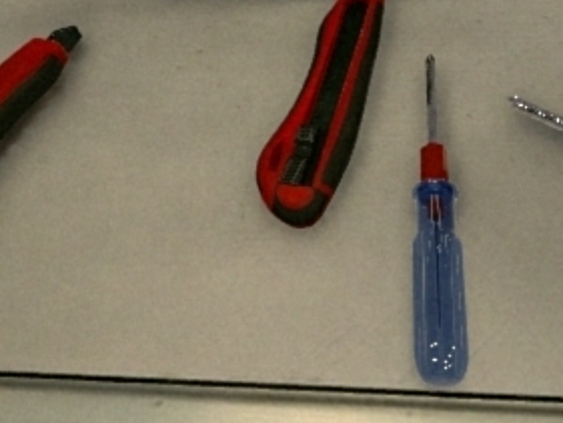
The distance between the camera and the point at (21, 181) comes out to 36.4 cm.
The point at (229, 245) has a depth from the camera of 31.9 cm.
Of the point at (61, 39) and the point at (513, 263), the one in front from the camera's view is the point at (513, 263).
Along the camera's viewing axis, the point at (481, 297) is 28.2 cm out.
A string stretched from the point at (305, 305) to the point at (229, 245) would measure 4.8 cm.
